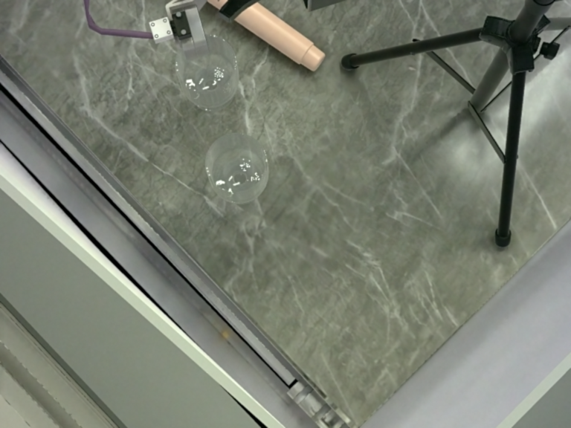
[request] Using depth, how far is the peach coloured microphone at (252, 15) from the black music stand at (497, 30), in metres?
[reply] 0.37 meters.
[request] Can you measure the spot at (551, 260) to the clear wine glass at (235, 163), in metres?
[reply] 0.41 meters.
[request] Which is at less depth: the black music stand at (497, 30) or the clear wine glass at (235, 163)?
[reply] The black music stand.
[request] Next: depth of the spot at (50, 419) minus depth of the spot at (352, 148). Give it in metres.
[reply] -0.84 meters.
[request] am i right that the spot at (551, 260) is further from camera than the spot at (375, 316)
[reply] No.
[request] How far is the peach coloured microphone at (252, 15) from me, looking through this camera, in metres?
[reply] 1.49 meters.
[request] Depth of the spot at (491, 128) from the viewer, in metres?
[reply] 1.50 meters.
